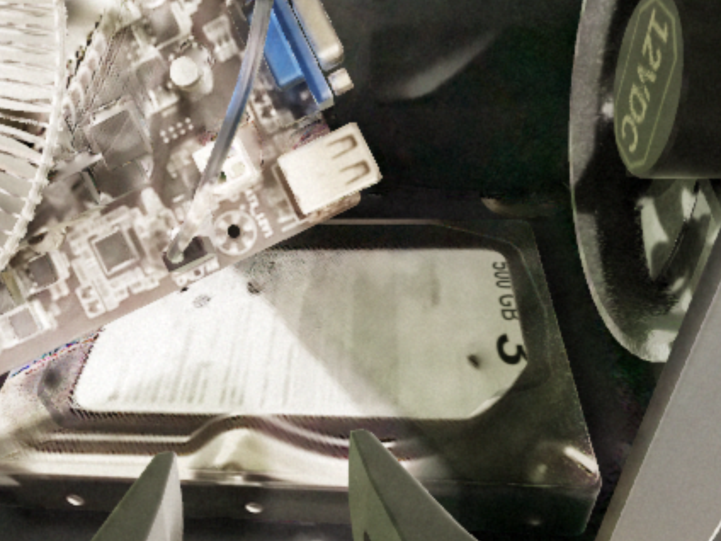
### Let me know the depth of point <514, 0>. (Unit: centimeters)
23 cm

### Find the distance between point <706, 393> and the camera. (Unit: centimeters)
9 cm

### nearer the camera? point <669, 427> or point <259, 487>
point <669, 427>

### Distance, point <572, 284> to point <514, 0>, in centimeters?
9 cm

